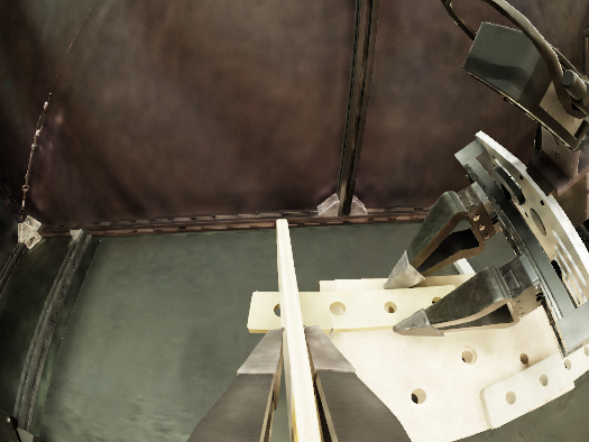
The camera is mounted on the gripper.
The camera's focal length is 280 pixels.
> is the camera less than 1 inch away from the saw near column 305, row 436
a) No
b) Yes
a
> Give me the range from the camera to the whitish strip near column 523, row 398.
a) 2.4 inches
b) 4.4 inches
b
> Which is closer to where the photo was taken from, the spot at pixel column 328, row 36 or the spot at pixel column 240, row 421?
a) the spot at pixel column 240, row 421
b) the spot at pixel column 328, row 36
a
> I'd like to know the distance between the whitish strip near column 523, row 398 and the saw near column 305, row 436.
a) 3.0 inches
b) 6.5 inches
b
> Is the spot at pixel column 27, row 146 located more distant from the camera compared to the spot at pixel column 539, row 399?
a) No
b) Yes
b
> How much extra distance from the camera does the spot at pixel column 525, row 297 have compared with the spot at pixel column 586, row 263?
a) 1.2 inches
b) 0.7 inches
a
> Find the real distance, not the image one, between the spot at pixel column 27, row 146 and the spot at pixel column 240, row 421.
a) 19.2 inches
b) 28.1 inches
a
